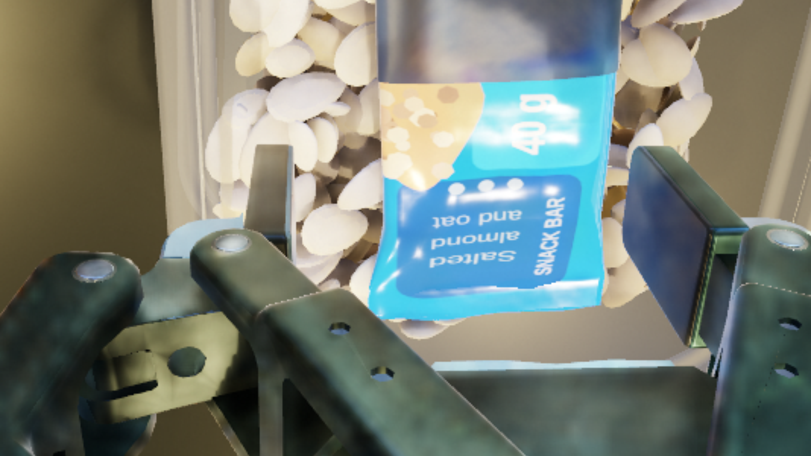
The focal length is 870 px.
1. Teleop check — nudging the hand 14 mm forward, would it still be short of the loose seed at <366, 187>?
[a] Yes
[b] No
a
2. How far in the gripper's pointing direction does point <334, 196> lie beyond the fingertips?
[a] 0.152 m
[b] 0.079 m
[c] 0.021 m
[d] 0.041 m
d
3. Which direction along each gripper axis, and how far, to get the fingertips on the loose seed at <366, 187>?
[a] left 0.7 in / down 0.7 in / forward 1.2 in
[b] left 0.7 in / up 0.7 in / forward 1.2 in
a
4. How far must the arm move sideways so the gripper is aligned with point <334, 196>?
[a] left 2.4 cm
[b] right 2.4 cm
a
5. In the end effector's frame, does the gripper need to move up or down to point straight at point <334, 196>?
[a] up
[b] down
b
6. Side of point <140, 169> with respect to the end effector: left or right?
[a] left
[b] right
a
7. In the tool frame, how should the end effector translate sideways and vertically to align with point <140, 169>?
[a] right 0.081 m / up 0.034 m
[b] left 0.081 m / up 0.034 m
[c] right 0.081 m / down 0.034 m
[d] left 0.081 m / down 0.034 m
d
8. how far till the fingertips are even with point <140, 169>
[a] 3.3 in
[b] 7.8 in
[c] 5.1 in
a
